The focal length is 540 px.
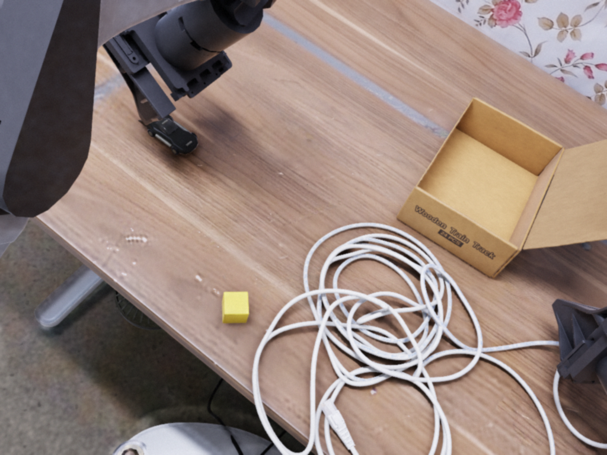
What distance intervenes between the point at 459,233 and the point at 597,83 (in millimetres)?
454

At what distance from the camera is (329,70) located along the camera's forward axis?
2.621ft

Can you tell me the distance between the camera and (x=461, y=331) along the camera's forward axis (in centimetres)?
61.2

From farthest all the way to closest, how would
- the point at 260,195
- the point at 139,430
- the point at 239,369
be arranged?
the point at 139,430 > the point at 260,195 > the point at 239,369

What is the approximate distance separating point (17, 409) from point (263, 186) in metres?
0.971

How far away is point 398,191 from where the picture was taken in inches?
27.66

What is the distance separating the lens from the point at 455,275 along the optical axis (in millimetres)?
651

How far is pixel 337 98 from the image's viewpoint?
771mm

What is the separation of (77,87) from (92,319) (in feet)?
4.101

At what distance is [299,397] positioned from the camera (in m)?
0.536

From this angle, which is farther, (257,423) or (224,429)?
(257,423)

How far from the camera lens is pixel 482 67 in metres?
0.878

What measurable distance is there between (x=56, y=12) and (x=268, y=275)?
16.00 inches

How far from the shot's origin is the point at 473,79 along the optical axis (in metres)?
0.856

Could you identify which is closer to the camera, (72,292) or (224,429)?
(224,429)

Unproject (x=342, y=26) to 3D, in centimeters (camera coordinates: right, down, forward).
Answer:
(6.3, -32.0, 85.9)

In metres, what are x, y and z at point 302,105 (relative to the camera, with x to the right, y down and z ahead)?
(-0.001, -0.170, 0.750)

